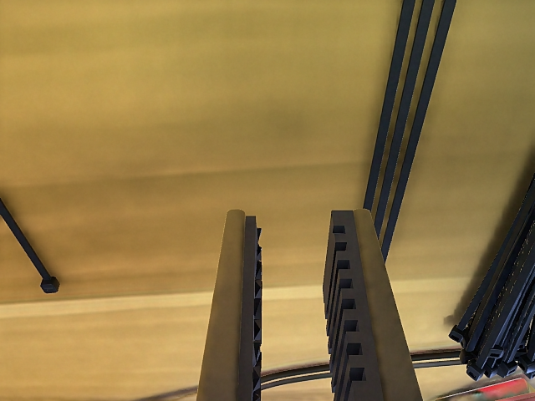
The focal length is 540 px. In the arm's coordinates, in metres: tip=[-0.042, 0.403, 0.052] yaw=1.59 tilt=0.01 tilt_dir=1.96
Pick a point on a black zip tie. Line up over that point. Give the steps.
Black zip tie: at (49, 286)
Going straight down, the gripper lands at: (286, 104)
Offset right in the picture ≈ -0.084 m
Offset up in the picture ≈ -0.073 m
Picture right, in the arm's axes = (cos(yaw), sin(yaw)) = (cos(1.59), sin(1.59)) = (-0.019, 1.000)
Picture up, in the arm's axes = (-sin(yaw), cos(yaw)) = (-1.000, -0.019)
Move = offset right × picture right + offset up × picture up = -0.084 × (-0.019, 1.000) + (-0.073) × (-1.000, -0.019) = (0.075, -0.083) m
Goal = tip + move = (-0.042, 0.403) + (0.075, -0.083) = (0.033, 0.320) m
Length of the move = √(0.075² + (-0.083)²) = 0.112 m
Lined up before the move (within 0.02 m)? 0.112 ≥ 0.02, so no
